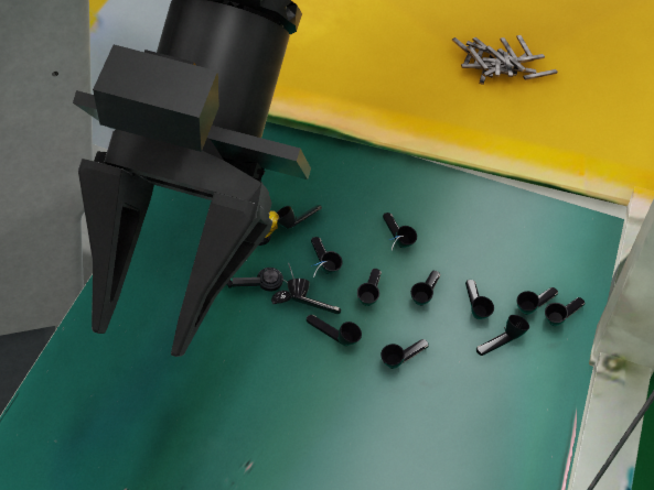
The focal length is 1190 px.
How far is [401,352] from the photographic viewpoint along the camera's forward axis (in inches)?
27.09

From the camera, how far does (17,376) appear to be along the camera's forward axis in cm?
96.5

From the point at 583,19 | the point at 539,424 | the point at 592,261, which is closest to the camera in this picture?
the point at 539,424

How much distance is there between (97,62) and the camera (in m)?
2.030

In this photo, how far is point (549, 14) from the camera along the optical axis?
953 mm

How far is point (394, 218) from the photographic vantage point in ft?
2.559

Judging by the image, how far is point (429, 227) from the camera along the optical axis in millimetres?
778

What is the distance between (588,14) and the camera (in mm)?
959

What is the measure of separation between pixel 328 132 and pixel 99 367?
253 millimetres

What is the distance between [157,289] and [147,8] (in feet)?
5.027

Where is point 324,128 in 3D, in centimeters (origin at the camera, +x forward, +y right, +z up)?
(82.5, -0.2, 8.1)

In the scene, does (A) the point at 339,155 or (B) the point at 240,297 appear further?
(A) the point at 339,155

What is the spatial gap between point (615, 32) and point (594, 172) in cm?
17.3

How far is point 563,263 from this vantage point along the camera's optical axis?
2.526ft

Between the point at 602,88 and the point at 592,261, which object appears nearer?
the point at 592,261

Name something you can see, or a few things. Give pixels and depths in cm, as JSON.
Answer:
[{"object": "dark grey wire", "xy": [635, 420], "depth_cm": 16.4}, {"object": "black earphone housing", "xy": [300, 285], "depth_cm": 71.2}]

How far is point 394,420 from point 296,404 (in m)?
0.055

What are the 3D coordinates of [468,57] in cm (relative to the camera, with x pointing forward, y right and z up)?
(89.4, 10.5, 14.0)
